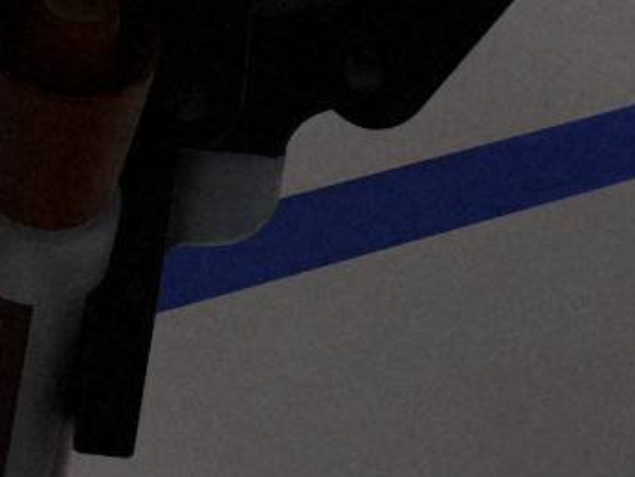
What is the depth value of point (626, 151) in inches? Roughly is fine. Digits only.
26
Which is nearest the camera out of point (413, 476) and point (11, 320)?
point (11, 320)
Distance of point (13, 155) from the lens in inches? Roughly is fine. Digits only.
11
